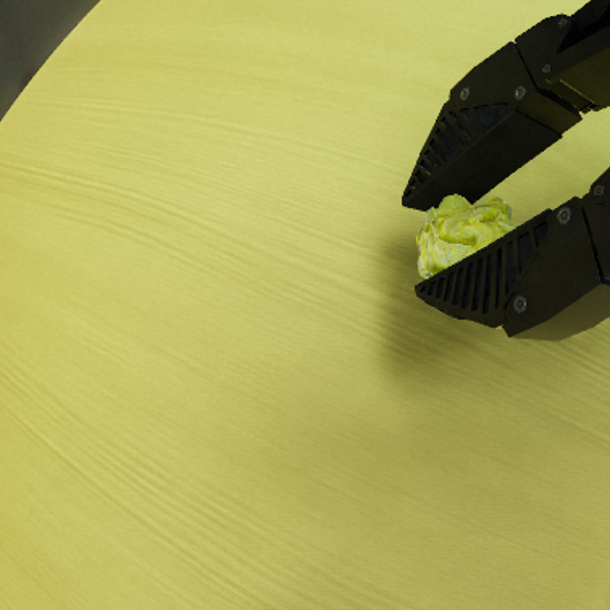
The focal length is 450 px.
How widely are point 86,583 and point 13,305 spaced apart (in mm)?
190

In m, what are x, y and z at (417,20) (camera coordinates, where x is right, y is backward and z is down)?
(0.082, -0.276, -0.211)

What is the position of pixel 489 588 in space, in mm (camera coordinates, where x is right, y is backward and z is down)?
(88, -167, 131)

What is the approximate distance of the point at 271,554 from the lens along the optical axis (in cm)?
19.0

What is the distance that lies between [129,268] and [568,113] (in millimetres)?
235

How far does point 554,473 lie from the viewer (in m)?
0.178

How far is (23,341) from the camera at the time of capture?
10.00 inches

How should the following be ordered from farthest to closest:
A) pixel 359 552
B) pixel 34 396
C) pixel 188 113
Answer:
pixel 188 113
pixel 34 396
pixel 359 552

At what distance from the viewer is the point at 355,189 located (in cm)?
24.0

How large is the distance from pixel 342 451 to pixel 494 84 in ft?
0.543

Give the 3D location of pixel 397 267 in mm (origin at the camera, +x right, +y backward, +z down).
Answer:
(47, -222, -20)

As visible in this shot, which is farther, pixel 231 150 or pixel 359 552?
pixel 231 150

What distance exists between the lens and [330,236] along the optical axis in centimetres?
23.4

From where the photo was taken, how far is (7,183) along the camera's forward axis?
1.005 ft

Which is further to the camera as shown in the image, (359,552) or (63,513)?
(63,513)

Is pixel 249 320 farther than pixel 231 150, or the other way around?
pixel 231 150

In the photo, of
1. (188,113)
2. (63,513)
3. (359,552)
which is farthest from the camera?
(188,113)

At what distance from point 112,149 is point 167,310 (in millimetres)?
140

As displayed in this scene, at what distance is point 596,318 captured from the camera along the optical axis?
0.108 metres

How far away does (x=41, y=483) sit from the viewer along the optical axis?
222 mm

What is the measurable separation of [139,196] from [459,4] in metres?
0.276

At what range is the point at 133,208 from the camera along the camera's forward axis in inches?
10.46

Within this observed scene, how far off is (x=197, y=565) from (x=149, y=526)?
0.033 meters
